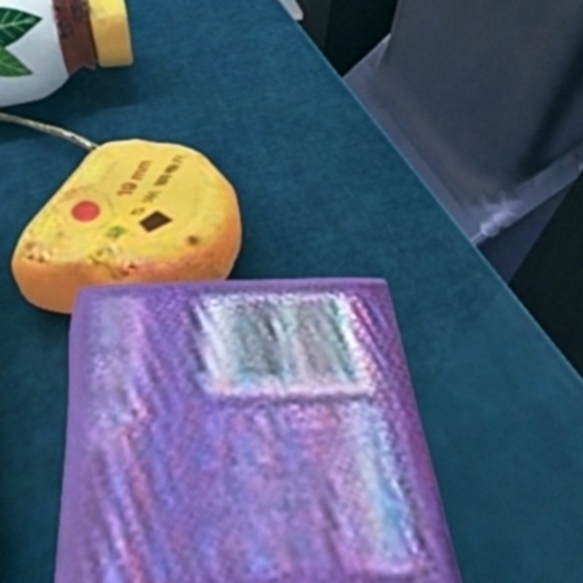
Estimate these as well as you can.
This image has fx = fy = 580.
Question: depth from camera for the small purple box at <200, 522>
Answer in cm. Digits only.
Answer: 9.3

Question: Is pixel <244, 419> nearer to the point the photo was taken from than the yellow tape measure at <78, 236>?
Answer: yes

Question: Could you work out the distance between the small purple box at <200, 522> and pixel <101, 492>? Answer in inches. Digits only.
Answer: 0.7

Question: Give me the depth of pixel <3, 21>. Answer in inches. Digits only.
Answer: 9.7

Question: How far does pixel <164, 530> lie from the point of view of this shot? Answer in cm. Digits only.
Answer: 9.2

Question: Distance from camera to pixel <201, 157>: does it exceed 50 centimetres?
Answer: no

